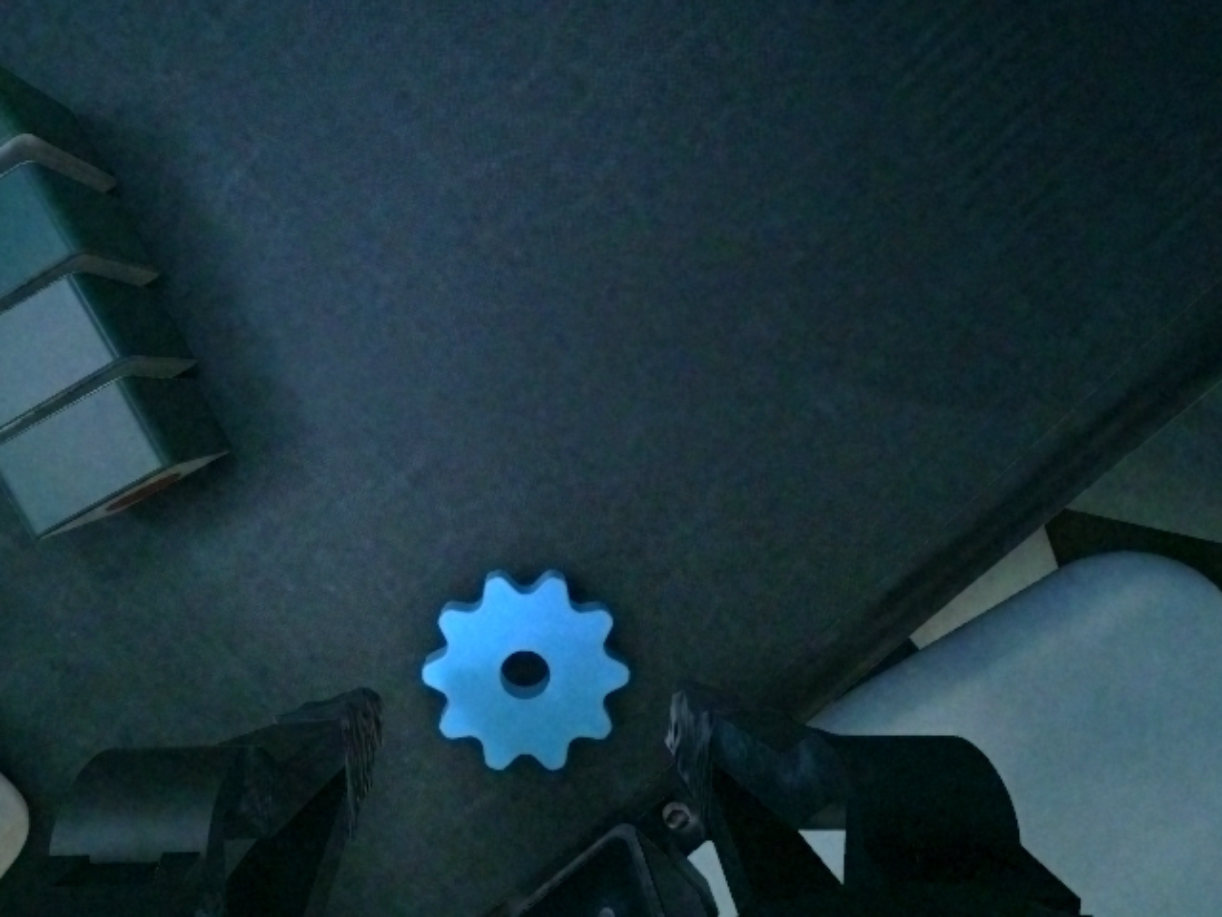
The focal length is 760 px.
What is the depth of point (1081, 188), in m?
0.192
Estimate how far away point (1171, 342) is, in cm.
19.6
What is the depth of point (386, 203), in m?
0.194
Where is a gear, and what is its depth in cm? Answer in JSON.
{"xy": [526, 621], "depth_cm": 19.4}
